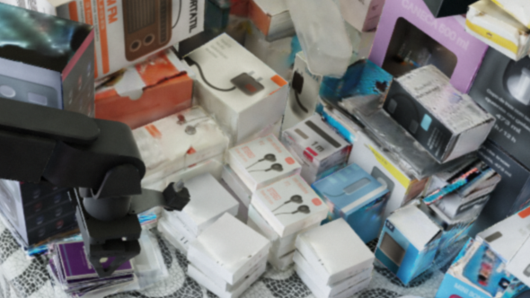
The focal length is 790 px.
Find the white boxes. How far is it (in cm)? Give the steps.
Position in the image: (341, 249)
Edges: (316, 227), (353, 274)
Size in pixels = √((353 - 316)² + (274 - 227)²) = 60 px
Physical size ≈ 7.9 cm
Depth = focal length · physical size / size in pixels = 790 · 7.9 / 60 = 104.0 cm
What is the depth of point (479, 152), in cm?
106.2
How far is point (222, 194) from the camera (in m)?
1.088
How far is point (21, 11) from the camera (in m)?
0.913
